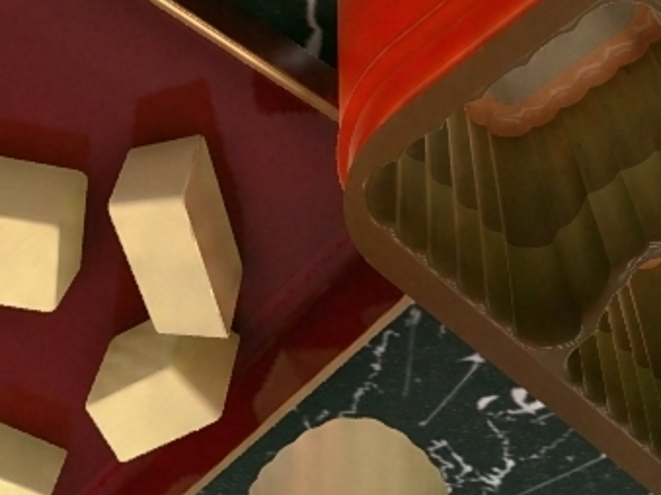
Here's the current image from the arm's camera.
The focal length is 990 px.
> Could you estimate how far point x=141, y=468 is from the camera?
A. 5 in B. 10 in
B.
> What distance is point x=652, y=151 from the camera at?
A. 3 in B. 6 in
B.
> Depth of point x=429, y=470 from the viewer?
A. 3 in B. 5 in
B.
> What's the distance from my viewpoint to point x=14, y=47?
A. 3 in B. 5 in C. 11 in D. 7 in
D.
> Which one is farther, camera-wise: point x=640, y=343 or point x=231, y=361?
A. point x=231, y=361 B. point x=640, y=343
A.
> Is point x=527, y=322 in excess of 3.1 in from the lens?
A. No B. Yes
B.
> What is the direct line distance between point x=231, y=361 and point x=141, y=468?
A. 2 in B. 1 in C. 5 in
A.
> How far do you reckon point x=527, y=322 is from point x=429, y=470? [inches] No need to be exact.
1 in.
